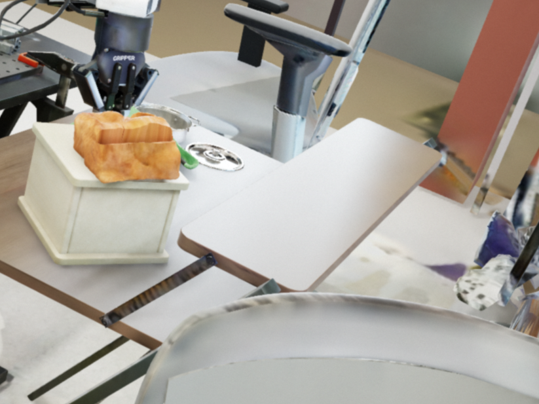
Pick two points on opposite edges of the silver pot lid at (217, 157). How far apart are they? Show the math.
Actual size ≈ 9.7 cm
Edges: (185, 147), (243, 166)
Size in the image = sqrt((243 - 185)^2 + (166 - 147)^2) = 61 px
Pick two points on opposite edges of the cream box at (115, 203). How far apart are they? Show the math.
Actual size ≈ 18.8 cm
Edges: (26, 186), (173, 215)
Size in the image = sqrt((173 - 26)^2 + (215 - 186)^2) = 150 px
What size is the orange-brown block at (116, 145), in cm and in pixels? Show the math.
Actual size ≈ 12.1 cm
Edges: (74, 148), (176, 143)
Size in the image = sqrt((176 - 74)^2 + (148 - 143)^2) = 102 px
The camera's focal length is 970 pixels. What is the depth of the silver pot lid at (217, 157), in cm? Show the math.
Distance from the camera = focal length * actual size / size in the image = 970 * 9.7 / 61 = 154.2 cm
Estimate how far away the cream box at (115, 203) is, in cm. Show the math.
Distance from the camera = focal length * actual size / size in the image = 970 * 18.8 / 150 = 121.6 cm
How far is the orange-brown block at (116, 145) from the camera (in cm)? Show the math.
Distance from the camera = focal length * actual size / size in the image = 970 * 12.1 / 102 = 115.1 cm
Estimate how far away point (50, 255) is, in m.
1.124
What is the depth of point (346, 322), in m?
0.793
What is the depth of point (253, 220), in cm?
107.2
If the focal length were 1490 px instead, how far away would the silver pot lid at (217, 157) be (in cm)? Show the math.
Distance from the camera = focal length * actual size / size in the image = 1490 * 9.7 / 61 = 236.9 cm
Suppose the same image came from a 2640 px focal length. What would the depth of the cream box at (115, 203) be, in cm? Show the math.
Distance from the camera = focal length * actual size / size in the image = 2640 * 18.8 / 150 = 330.9 cm
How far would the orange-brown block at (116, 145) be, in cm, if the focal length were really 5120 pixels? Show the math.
Distance from the camera = focal length * actual size / size in the image = 5120 * 12.1 / 102 = 607.4 cm
